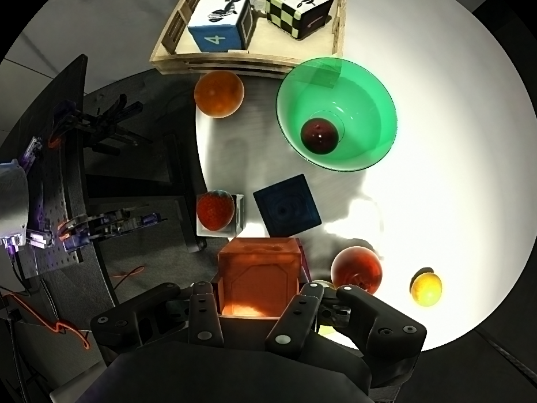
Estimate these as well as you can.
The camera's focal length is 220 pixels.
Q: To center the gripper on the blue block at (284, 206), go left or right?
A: Right.
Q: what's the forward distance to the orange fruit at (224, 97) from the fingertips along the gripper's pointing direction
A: 0.103 m.
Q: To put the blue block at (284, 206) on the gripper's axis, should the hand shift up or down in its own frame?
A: Up.
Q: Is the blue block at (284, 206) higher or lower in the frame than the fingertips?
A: Higher.
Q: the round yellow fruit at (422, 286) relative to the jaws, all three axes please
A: Right: 0.254 m, down: 0.080 m, forward: 0.124 m.
